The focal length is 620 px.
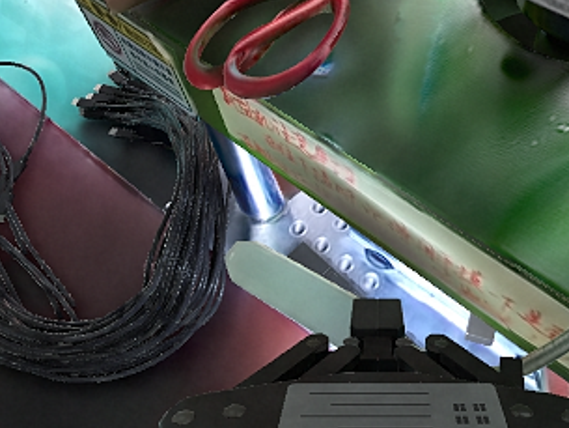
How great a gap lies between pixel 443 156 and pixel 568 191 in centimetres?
4.8

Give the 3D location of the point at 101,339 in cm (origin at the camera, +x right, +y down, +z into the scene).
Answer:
(-12.1, 8.4, 45.0)

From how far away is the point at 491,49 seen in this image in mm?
255

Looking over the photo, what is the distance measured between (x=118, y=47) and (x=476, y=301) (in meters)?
0.235

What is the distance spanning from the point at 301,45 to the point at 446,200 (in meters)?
0.100

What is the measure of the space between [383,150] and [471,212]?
4.2cm

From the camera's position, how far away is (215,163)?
1.647 ft

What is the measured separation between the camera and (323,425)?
0.418 ft

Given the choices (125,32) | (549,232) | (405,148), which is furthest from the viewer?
(125,32)

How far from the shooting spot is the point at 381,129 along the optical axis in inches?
9.55

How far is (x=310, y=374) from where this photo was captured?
0.155 m

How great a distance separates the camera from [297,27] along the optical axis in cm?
27.8

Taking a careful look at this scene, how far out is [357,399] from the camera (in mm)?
135

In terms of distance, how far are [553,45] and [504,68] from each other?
0.186 ft

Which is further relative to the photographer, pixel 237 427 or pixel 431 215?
pixel 431 215

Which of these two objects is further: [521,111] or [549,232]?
[521,111]

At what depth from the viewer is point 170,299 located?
43.7cm

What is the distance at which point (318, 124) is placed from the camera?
0.249 m

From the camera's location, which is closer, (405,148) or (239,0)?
(405,148)

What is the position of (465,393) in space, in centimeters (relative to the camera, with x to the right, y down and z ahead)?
(4.0, 3.9, 13.3)

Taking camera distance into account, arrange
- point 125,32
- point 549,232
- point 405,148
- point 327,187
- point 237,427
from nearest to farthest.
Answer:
point 237,427, point 549,232, point 405,148, point 327,187, point 125,32

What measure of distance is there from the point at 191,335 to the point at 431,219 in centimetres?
27.4

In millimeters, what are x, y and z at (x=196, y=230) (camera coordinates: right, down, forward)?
(-60, 11, 451)
